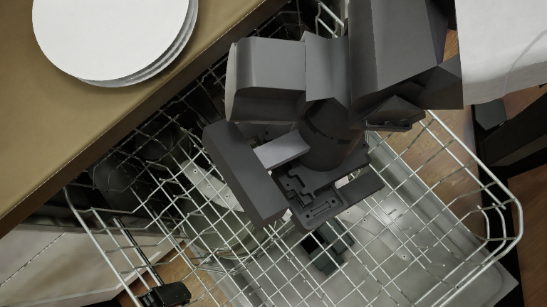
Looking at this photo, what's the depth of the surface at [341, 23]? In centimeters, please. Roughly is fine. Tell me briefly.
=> I'd say 70 cm.
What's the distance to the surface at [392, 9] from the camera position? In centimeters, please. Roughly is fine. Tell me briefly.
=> Depth: 26 cm.
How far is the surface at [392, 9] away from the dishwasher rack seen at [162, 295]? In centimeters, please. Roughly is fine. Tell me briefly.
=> Estimated: 60 cm.
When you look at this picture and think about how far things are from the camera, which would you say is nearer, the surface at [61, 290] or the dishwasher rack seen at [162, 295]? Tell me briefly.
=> The dishwasher rack seen at [162, 295] is in front.
